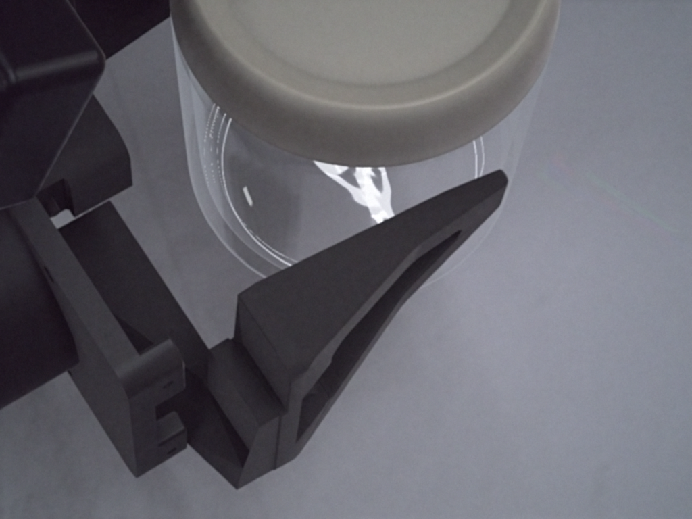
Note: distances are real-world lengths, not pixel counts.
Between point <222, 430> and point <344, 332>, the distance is 46 millimetres.
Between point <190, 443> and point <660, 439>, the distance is 137 millimetres.
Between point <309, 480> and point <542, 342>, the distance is 73 millimetres.
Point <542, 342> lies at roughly 514 millimetres from the camera.
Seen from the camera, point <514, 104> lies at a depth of 402 millimetres.
